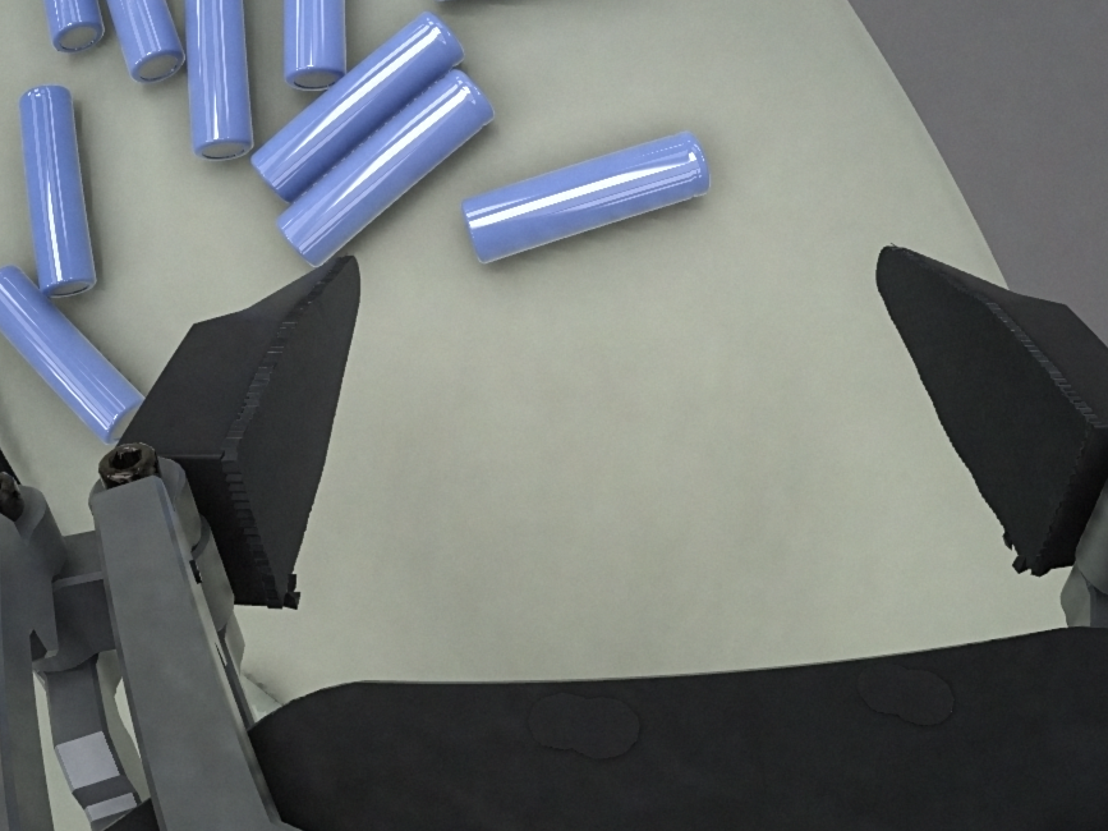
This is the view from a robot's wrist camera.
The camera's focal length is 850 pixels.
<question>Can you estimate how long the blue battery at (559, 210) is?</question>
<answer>6.5 centimetres</answer>
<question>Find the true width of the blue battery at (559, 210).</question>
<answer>1.8 centimetres</answer>
